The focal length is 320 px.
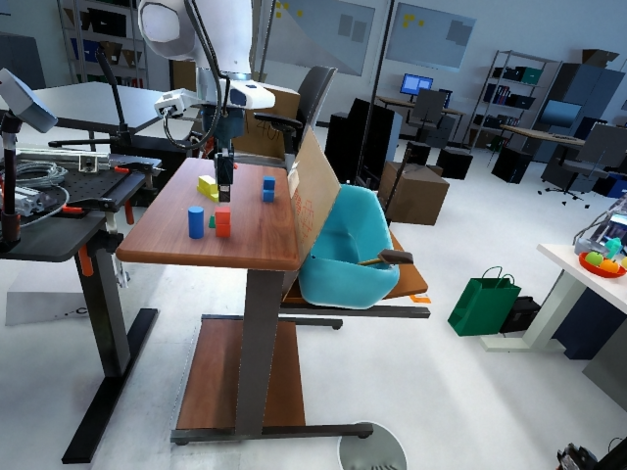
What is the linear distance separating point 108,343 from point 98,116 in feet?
3.480

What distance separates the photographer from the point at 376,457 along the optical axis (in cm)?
104.1

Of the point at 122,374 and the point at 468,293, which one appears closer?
the point at 122,374

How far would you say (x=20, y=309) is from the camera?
1.259 m

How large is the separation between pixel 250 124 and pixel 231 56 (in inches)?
53.07

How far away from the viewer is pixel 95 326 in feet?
3.235

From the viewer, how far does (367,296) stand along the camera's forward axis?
27.80 inches

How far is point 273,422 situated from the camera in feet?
3.404

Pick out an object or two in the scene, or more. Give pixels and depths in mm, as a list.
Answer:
- coiled grey cable (50, 181): 758 mm
- teal tub (344, 255): 945 mm
- blue cylinder (192, 216): 624 mm

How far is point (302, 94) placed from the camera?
206.8 cm

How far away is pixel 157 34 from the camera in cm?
48.0

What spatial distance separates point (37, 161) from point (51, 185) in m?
0.161

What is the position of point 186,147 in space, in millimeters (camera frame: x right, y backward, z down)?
(-165, -410, -114)

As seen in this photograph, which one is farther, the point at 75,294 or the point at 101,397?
the point at 75,294

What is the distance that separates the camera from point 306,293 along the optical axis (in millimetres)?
715

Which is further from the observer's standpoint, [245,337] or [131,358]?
[131,358]

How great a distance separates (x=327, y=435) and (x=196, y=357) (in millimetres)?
552

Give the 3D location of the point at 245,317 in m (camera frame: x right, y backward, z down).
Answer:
(-0.160, -0.742, 0.194)
